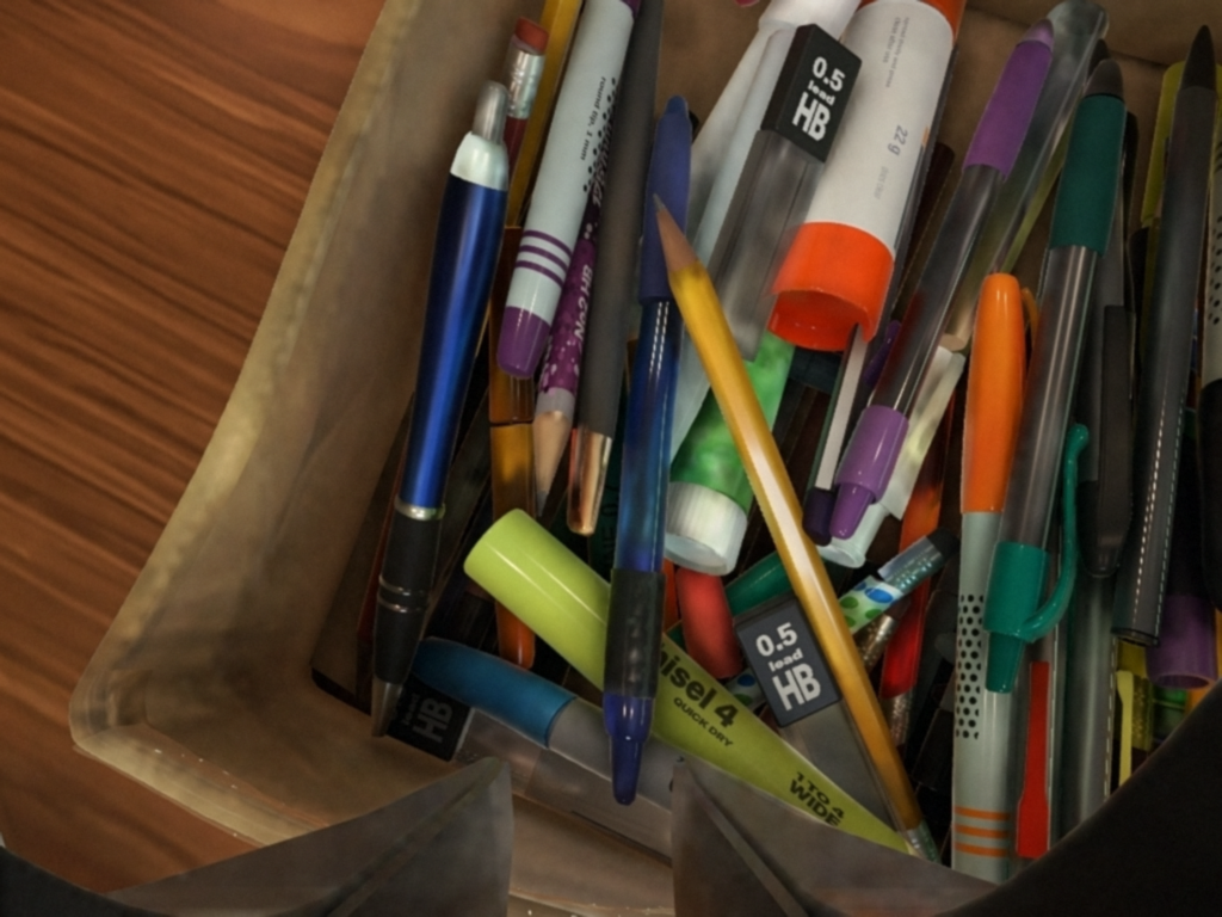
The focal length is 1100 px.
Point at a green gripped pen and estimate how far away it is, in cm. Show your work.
Position in the image: (1087, 153)
Edge pixels: (1011, 692), (1121, 70)
Size in pixels = √((1121 - 1011)² + (692 - 70)²) = 632 px
Real size ≈ 13.1 cm
Distance from the camera = focal length × real size / size in pixels = 1100 × 13.1 / 632 = 22.8 cm
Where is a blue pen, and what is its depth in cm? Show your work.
Position in the image: (641, 553)
Edge pixels: (620, 803), (678, 95)
Size in pixels = √((678 - 620)² + (803 - 95)²) = 710 px
Real size ≈ 14.2 cm
Distance from the camera = focal length × real size / size in pixels = 1100 × 14.2 / 710 = 22.0 cm
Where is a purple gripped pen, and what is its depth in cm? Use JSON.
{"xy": [945, 264], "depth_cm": 23.1}
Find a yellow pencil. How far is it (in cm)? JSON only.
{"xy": [812, 597], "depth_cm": 22.4}
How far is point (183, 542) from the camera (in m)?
0.170
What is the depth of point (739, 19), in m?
0.283
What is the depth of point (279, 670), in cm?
24.1
